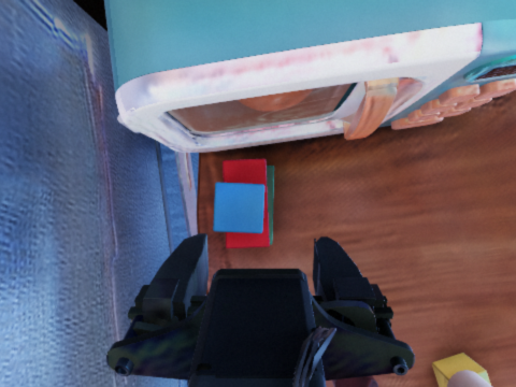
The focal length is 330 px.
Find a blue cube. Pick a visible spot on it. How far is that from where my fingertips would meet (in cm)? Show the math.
Where the fingertips would meet: pixel (262, 255), depth ≈ 17.1 cm
Blue cube: pixel (232, 202), depth ≈ 19.5 cm
Ahead = object depth − fingertip depth = 19.5 − 17.1 = 2.4 cm
Right of the fingertips ≈ -1.8 cm
Down from the fingertips ≈ -2.6 cm
Distance = √(ahead² + right² + down²) = √(2.4² + (-1.8)² + (-2.6)²) = 4.0 cm
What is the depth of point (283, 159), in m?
0.28
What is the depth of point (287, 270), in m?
0.10
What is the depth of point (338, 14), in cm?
13.2
